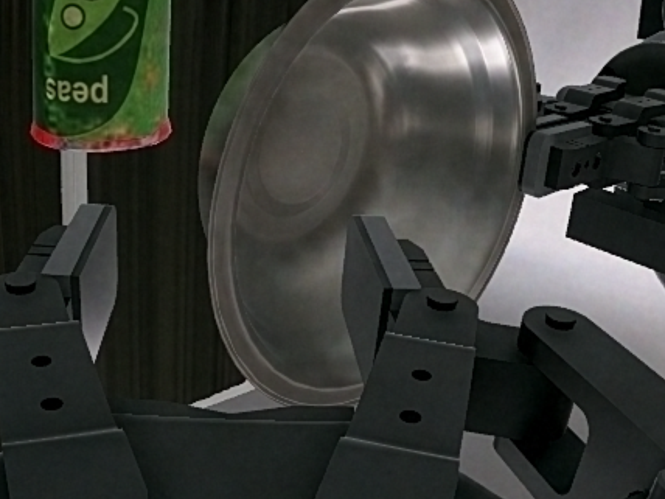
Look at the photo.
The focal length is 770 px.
Quick one: depth of the spot at pixel x=449, y=30? Round it. Don't use digits.
Nine inches.

Would you say the spot at pixel x=319, y=219 is behind the spot at pixel x=101, y=240, depth-wise, from the camera's view? True or false?
True.

Could you check which is nearer to the camera, the spot at pixel x=135, y=271 or the spot at pixel x=491, y=330?
The spot at pixel x=491, y=330.

How far do you reckon the spot at pixel x=533, y=97 is from the spot at pixel x=67, y=204? Round it. Don't use digits.
Thirty-six inches.

Tell me the distance between the camera and the spot at pixel x=533, y=97. Round it. Don't use digits.
Ten inches.

How far does the camera sit from the spot at pixel x=67, y=204? Round it. Don't use digits.
Forty-one inches.

